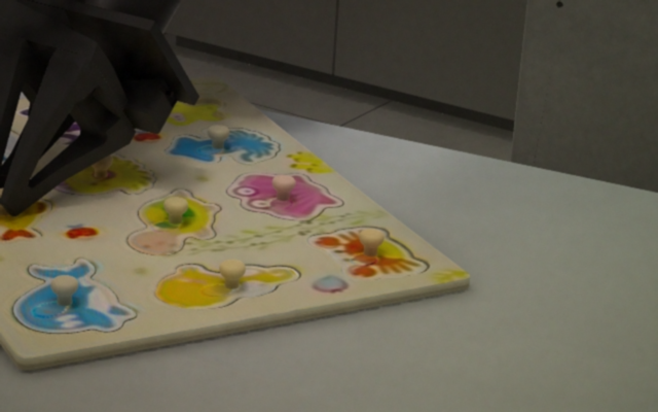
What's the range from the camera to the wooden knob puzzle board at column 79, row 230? 802mm
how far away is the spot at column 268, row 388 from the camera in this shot 683mm
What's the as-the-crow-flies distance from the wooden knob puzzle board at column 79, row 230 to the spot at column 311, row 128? 211mm
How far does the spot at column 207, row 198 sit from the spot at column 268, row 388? 186mm
